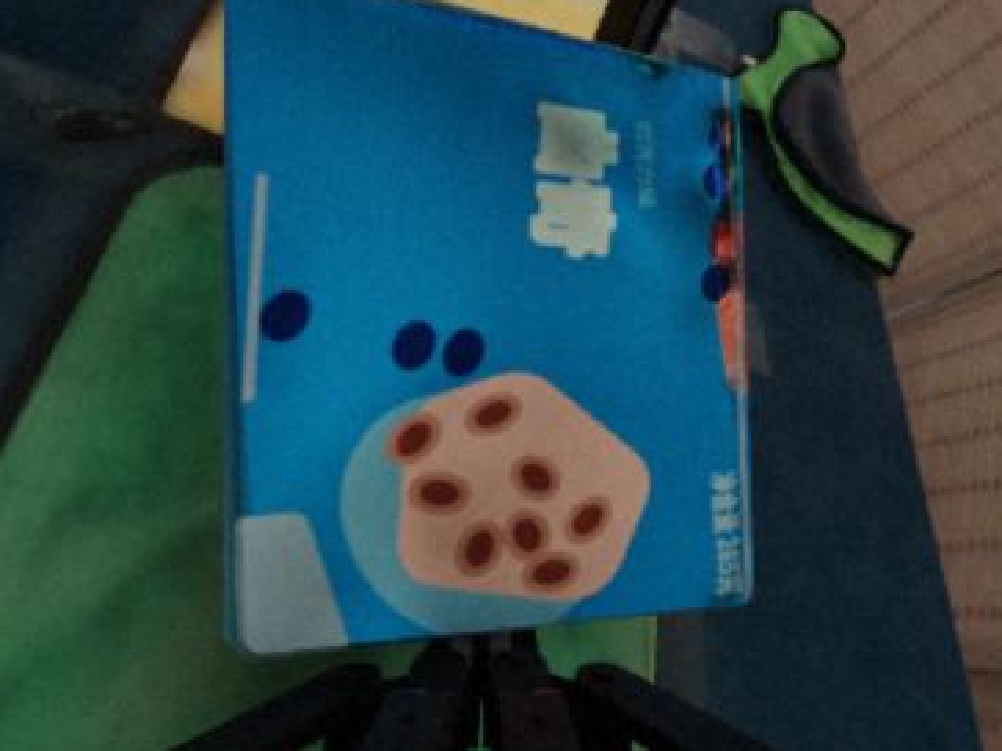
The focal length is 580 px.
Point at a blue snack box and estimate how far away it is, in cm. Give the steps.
Position in the image: (476, 285)
Endpoints: (488, 14), (488, 635)
Size in pixels = 635 − 14 = 621 px
True size ≈ 15.6 cm
Depth = focal length × true size / size in pixels = 580 × 15.6 / 621 = 14.6 cm
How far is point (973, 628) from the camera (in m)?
0.584
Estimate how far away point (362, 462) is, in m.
0.131
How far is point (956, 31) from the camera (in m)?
0.723
